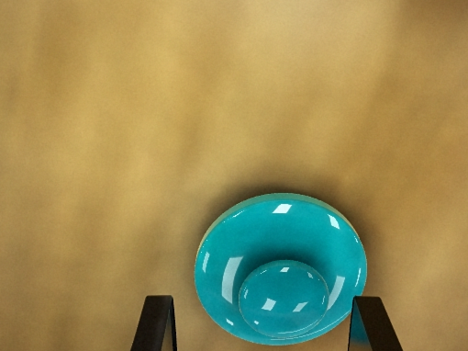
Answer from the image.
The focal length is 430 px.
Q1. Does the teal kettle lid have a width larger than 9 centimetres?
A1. No

